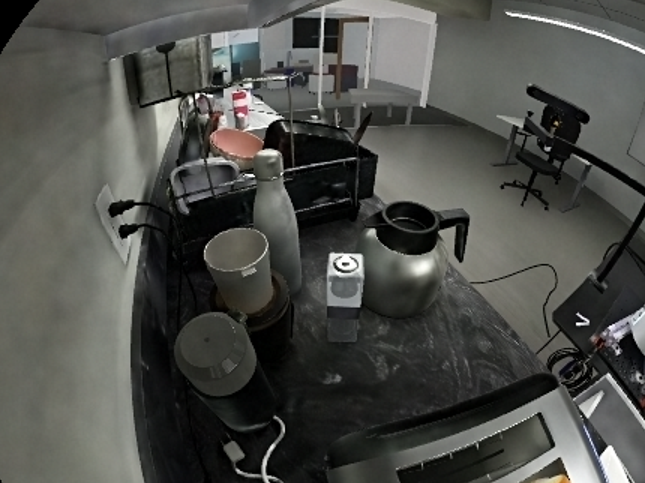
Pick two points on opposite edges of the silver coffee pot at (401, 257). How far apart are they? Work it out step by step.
Physical size: about 20.2 cm
Edge pixels: (398, 319), (417, 202)
Size in pixels = sqrt((417 - 398)^2 + (319 - 202)^2) = 119 px
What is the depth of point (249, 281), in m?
0.293
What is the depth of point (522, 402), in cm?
19.7
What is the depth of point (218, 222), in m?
0.512
